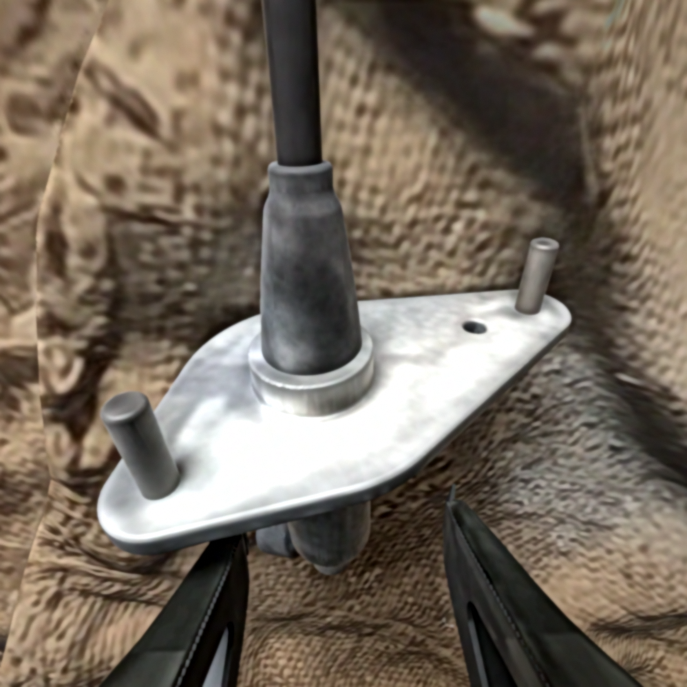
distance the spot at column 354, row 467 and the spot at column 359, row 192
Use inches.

2.4 in

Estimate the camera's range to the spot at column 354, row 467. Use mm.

70 mm

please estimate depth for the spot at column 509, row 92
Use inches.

3.2 in

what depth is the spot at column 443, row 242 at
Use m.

0.107 m

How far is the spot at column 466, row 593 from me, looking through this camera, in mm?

81 mm

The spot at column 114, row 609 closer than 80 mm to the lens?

no

